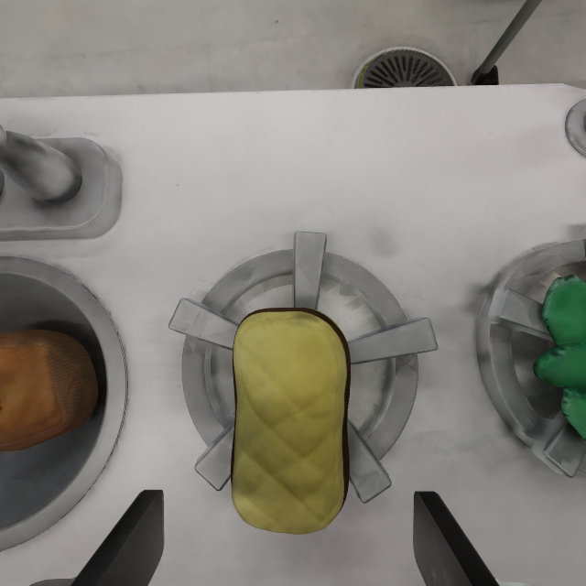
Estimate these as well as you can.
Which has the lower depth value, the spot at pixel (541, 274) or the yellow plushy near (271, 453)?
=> yellow plushy near (271, 453)
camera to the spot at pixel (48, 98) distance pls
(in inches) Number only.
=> 8.1
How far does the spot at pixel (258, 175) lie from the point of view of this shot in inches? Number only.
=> 7.8
